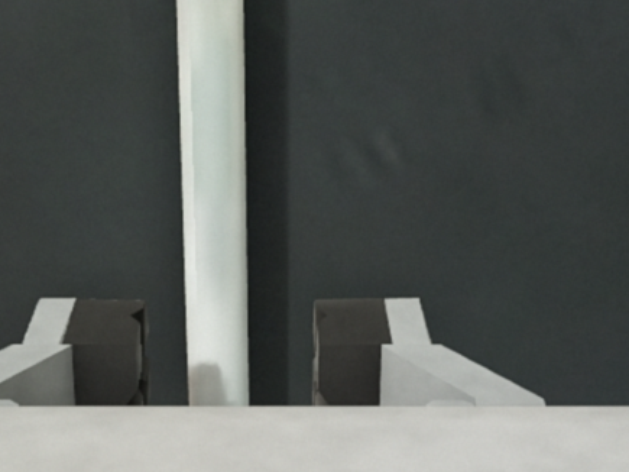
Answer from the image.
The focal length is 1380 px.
- Does the point at (259, 433) appear closer to the camera than the pole at (217, 252) in this picture?
= Yes.
- Does the point at (242, 144) appear closer to the camera than the point at (518, 409) in this picture?
= No.
- Does the point at (346, 397) appear closer to the camera than the point at (224, 306) in this picture?
= Yes.
- From the camera, how far is the point at (139, 368) (cm)? Just the number.
= 18.0
- how far apart the pole at (217, 252) and the point at (259, 433)
In cm, please. Just the number.
= 7.6
- Distance of the point at (65, 340) from the lens (cm)? Just the number.
= 17.5
